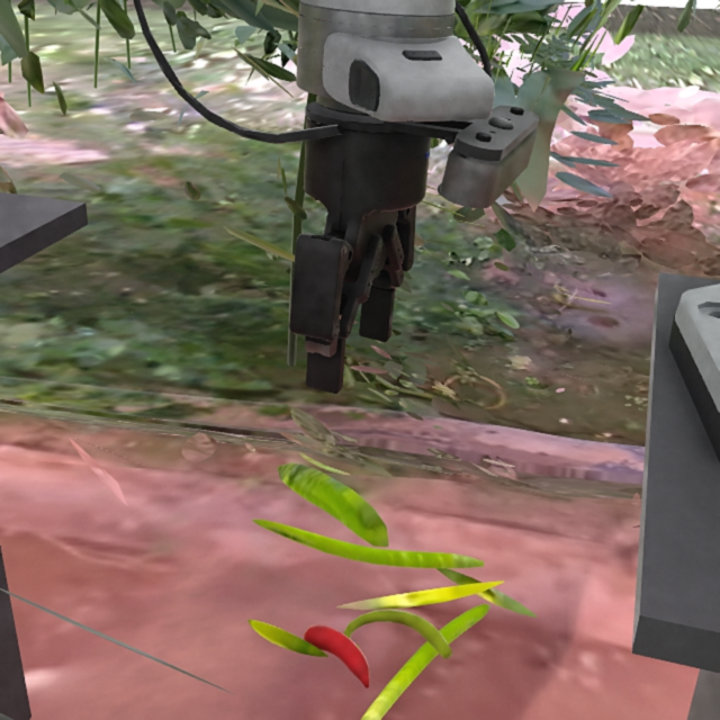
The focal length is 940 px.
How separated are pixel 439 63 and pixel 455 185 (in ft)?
0.208

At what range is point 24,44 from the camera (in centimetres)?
117.1

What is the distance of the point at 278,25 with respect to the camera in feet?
3.613

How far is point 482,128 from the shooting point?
1.693ft

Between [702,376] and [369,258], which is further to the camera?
[369,258]

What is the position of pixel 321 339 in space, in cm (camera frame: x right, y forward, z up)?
(-2.3, 55.5, 1.2)

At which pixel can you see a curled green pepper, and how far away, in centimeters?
(368, 618), 71.0 centimeters

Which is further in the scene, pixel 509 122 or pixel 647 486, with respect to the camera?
pixel 509 122

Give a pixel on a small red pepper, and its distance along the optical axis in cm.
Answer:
[335, 646], 67.2 cm

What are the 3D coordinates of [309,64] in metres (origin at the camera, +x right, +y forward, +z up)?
(-0.028, 0.520, 0.163)

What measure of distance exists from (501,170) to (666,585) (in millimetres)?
304

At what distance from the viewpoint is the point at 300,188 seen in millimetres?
1101

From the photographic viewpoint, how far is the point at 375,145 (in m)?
0.528

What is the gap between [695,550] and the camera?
24.6cm

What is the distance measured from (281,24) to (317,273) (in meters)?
0.678

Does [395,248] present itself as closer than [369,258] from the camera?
No

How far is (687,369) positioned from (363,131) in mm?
261

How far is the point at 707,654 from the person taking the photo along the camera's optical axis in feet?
0.730

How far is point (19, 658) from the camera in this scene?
0.595 metres
